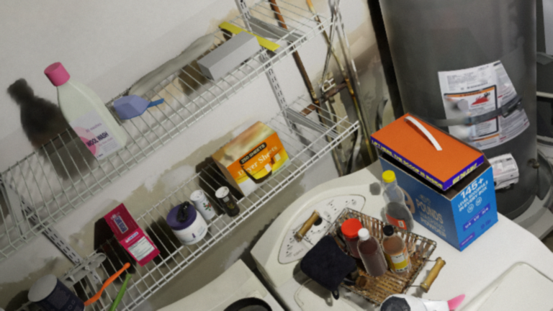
Q: Distance of the dark cloth at (325,271) from the lens (metres)? Use a full sentence.
A: The dark cloth at (325,271) is at a depth of 1.52 m.
Q: Tell me how far into the scene the wire basket at (402,285) sits, measured from the camera. I need it in metres. Use a full sentence.
A: From the lens, the wire basket at (402,285) is about 1.51 m away.
Q: Need depth of the spot at pixel (521,136) from the camera. I need it in metres. Use a full sentence.
A: The photo places the spot at pixel (521,136) at a depth of 1.85 m.
